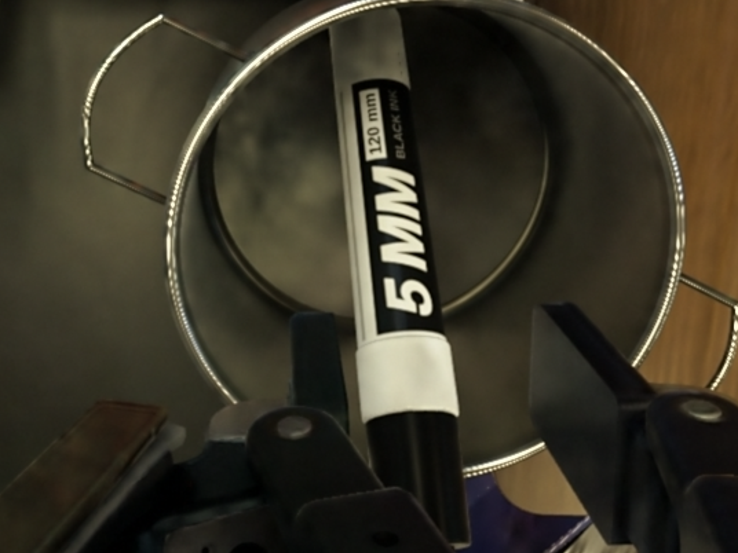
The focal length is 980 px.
> Check whether the distance from the camera to the surface at [390, 48] exceeds 30 centimetres.
A: No
B: Yes
A
> Would you say the surface at [563, 354] sits under 9 centimetres away from the camera?
A: Yes
B: No
B
> What is the depth value of the surface at [441, 292]?
A: 40.8 centimetres
B: 25.8 centimetres
B
> By what amount is the surface at [295, 263] deeper than the surface at [609, 172]?
A: 3.6 centimetres
B: 2.4 centimetres
C: 1.6 centimetres
D: 1.1 centimetres
A
> Tell me the distance between the surface at [563, 354] and the surface at [441, 292].
A: 20.2 centimetres
B: 5.2 centimetres
C: 10.3 centimetres
D: 2.7 centimetres
C
> How far off is the surface at [73, 3] from whoever took this picture?
A: 10.2 centimetres
B: 48.7 centimetres
C: 22.3 centimetres
C
> Estimate the distance from the camera to the surface at [561, 110].
A: 4.9 centimetres
B: 10.9 centimetres
C: 23.8 centimetres
C
